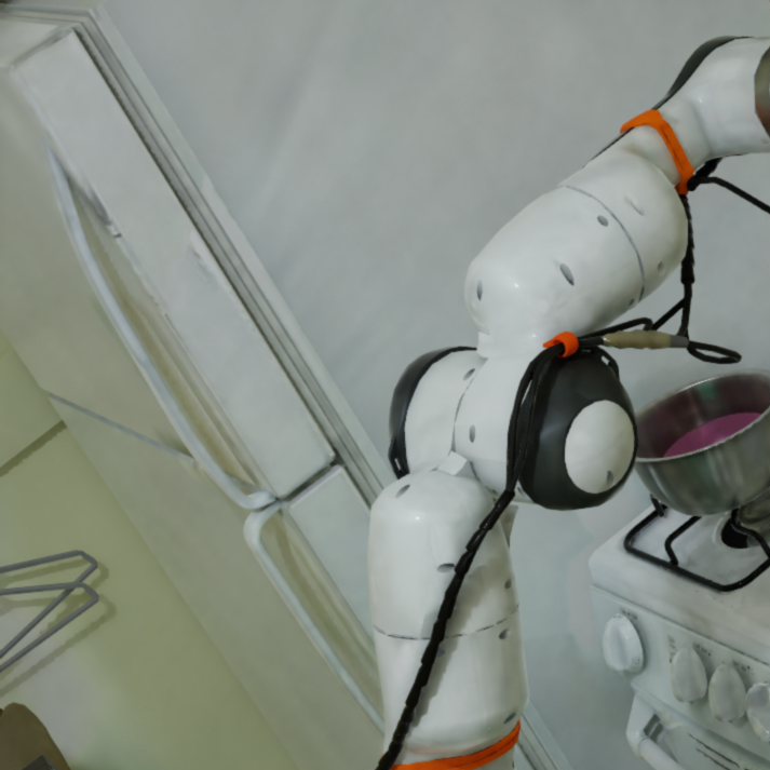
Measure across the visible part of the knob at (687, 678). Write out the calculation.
Real span ≈ 5.1 cm
Edge pixels: (680, 648), (693, 699)
Apparent span = √((693 − 680)² + (699 − 648)²) = 53 px
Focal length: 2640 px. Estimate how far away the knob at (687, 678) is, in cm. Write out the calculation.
Depth = focal length × real span ÷ apparent span = 2640 × 5.1 ÷ 53 = 254.0 cm
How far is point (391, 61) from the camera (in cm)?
256.2
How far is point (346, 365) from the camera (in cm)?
258.9
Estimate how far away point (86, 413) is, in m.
3.066
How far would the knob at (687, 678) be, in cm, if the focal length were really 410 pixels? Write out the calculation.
Depth = focal length × real span ÷ apparent span = 410 × 5.1 ÷ 53 = 39.5 cm
